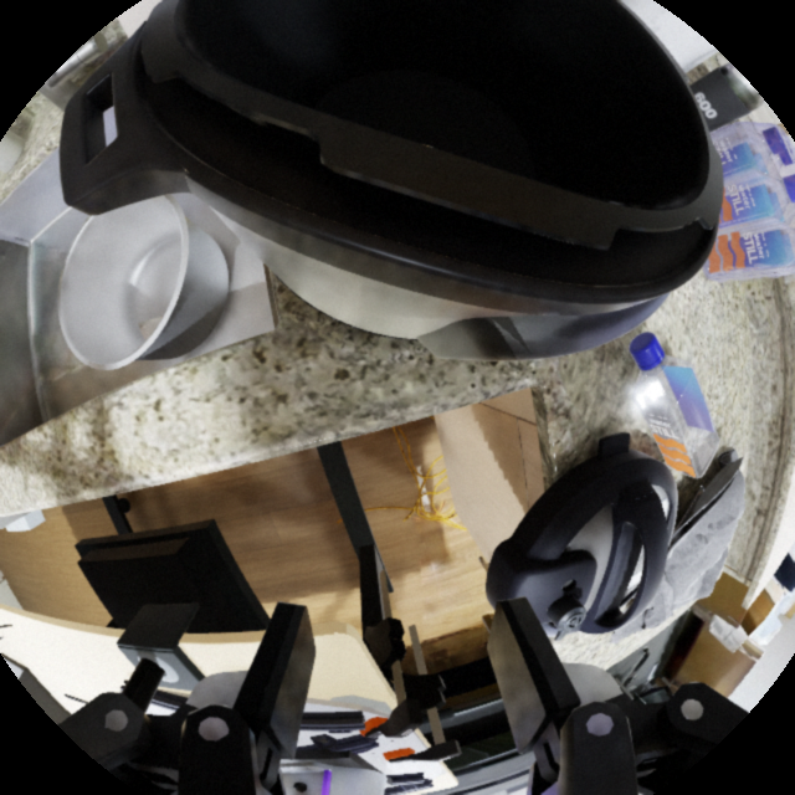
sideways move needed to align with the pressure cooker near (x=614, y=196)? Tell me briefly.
103 mm to the right, approximately.

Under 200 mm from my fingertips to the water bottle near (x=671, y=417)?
no

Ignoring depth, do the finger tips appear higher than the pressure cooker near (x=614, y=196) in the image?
No.

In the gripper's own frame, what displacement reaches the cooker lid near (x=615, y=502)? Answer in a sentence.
Go 190 mm to the right, 45 mm down and 154 mm forward.

